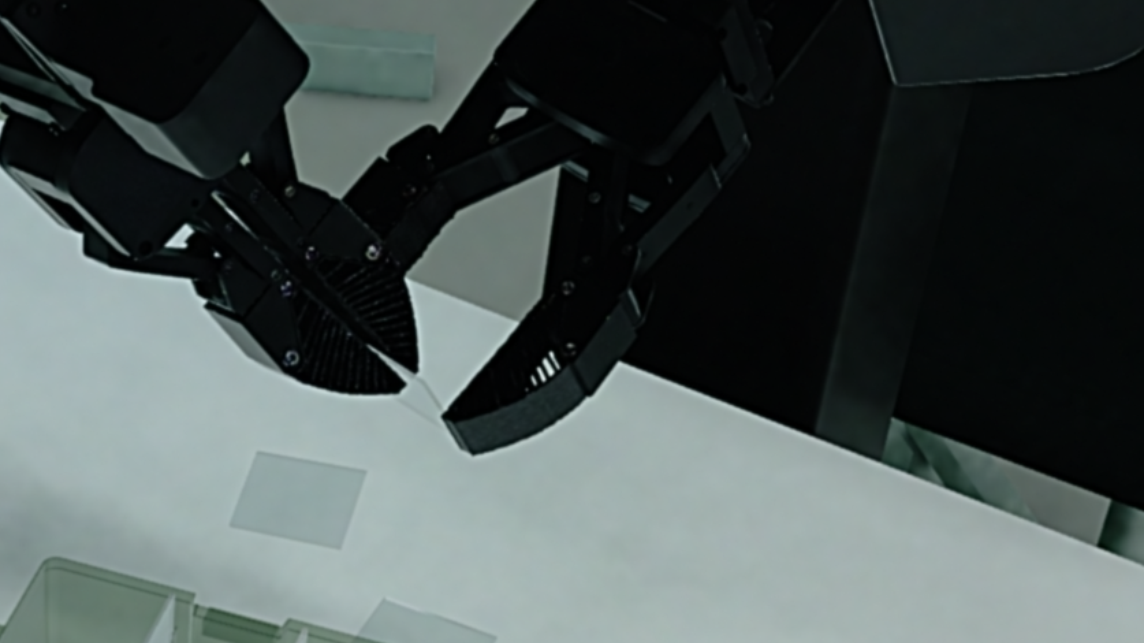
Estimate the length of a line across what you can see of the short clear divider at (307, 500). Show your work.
Physical size: about 4.7 cm
Endpoints: (243, 487), (353, 510)
Size in pixels = sqrt((353 - 243)^2 + (510 - 487)^2) = 112 px
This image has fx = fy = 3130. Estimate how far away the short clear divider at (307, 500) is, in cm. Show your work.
Depth = focal length * physical size / size in pixels = 3130 * 4.7 / 112 = 131.3 cm
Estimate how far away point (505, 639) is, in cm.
124.2
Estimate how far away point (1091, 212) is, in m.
1.974
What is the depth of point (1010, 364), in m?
1.860
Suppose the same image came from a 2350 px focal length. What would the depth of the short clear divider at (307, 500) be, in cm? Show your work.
Depth = focal length * physical size / size in pixels = 2350 * 4.7 / 112 = 98.6 cm
